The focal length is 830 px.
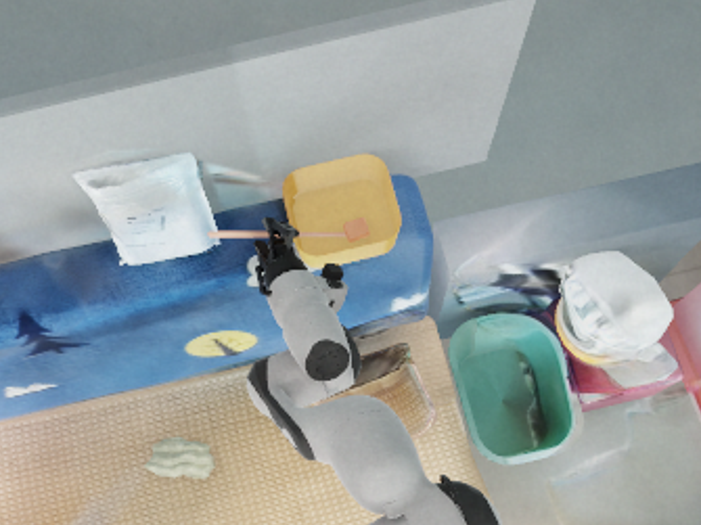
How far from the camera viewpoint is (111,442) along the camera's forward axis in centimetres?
185.4

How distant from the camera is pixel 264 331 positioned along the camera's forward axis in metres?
1.775

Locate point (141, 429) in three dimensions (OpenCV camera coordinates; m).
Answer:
(-0.481, 0.384, 1.863)

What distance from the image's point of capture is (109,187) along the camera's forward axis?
1384 millimetres

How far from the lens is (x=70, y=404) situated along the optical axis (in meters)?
1.883

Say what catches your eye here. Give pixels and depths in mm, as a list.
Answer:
- yellow container (323, 189): 1619 mm
- green plastic basket (522, 383): 2274 mm

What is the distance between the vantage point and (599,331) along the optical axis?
192.0 centimetres

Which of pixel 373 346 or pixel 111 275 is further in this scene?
pixel 373 346

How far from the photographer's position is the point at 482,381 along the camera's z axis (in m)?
2.277

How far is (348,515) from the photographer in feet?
5.871

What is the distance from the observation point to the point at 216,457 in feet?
6.044

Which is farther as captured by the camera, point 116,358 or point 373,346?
point 373,346

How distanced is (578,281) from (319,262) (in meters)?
0.720

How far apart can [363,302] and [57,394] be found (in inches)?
27.82

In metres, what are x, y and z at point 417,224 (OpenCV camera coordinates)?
(0.129, -0.072, 1.608)

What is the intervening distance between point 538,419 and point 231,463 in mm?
879

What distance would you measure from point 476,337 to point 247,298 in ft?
2.592

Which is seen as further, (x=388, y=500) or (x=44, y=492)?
(x=44, y=492)
